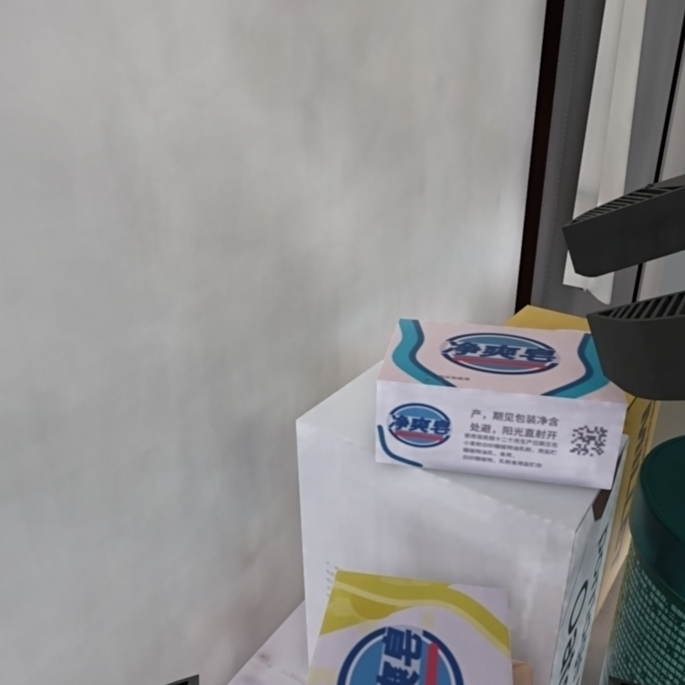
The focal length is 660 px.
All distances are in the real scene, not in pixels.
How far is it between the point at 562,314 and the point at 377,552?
0.653ft

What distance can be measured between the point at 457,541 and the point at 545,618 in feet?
0.139

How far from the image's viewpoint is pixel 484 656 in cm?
20.9

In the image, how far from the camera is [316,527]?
1.032 ft

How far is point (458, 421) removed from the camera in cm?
24.9

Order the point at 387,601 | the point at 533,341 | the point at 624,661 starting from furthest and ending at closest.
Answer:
the point at 624,661 → the point at 533,341 → the point at 387,601

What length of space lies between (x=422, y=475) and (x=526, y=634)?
0.074m

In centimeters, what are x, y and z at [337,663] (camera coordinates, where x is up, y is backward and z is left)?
(-10.0, -20.7, 0.1)

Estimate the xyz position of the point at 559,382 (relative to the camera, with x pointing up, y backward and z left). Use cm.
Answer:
(-1.5, -24.5, -8.2)

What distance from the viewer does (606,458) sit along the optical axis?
242 mm

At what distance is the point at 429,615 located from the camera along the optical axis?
225 millimetres

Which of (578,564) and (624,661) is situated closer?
(578,564)

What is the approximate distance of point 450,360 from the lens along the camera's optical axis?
262 mm

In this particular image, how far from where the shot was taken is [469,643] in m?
0.214

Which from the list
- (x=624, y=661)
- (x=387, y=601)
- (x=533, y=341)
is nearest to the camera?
(x=387, y=601)

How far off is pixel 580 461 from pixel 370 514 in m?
0.093

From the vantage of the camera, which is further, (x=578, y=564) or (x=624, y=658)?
(x=624, y=658)

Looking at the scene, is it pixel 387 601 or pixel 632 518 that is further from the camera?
pixel 632 518

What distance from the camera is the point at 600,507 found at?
25.9 centimetres

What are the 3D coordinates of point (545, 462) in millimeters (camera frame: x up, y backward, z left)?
(-45, -248, -77)

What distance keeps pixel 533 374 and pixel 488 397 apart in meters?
0.023

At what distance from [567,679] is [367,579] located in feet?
0.410

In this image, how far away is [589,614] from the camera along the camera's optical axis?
0.306 m
